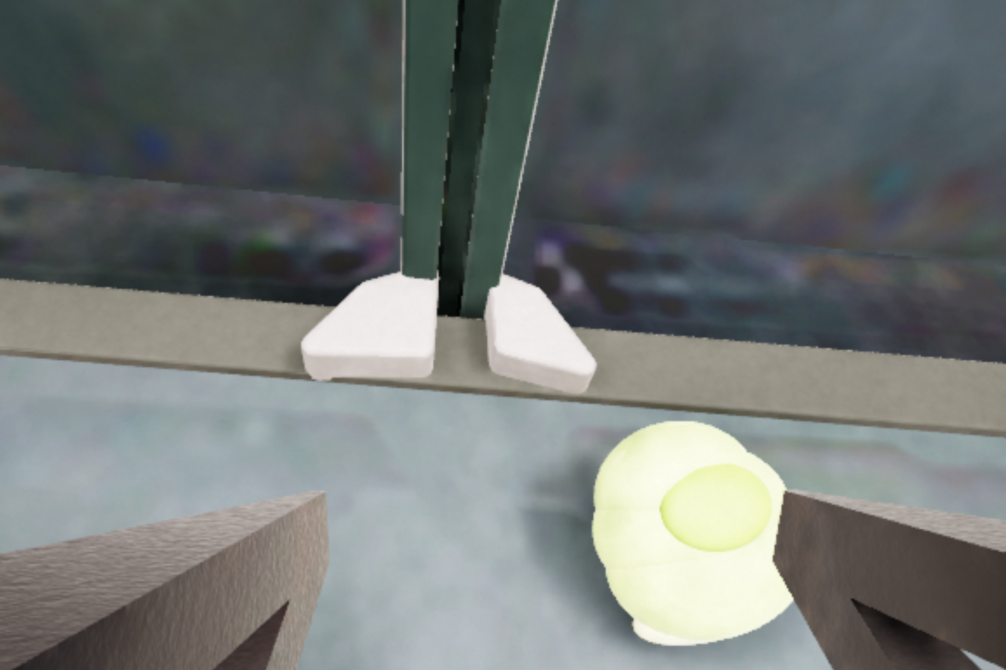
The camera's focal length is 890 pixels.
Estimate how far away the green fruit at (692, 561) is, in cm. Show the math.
Real size ≈ 4.7 cm
Edges: (684, 421), (698, 643)
Apparent size = sqrt((698 - 684)^2 + (643 - 421)^2) = 222 px
Distance = focal length * real size / apparent size = 890 * 4.7 / 222 = 18.8 cm
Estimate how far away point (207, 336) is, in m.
0.227
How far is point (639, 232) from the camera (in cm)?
29.7
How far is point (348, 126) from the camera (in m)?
0.263
